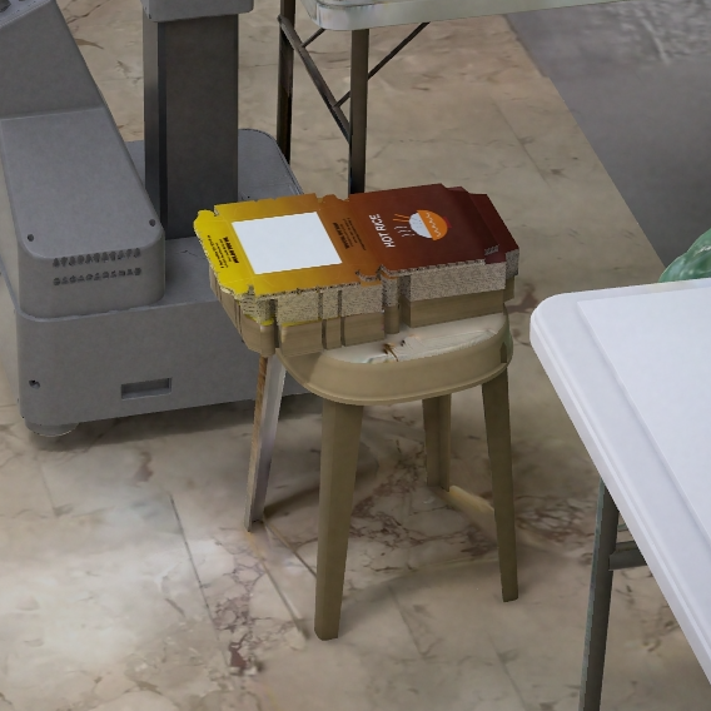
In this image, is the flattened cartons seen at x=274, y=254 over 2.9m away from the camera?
yes

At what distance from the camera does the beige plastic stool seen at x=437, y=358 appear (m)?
4.29

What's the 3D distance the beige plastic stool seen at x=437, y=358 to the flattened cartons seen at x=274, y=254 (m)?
0.26

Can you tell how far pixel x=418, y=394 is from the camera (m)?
4.30

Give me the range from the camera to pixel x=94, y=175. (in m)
4.72

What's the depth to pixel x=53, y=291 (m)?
4.69

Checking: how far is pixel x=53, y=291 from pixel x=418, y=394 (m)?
0.67

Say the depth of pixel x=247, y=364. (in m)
4.84

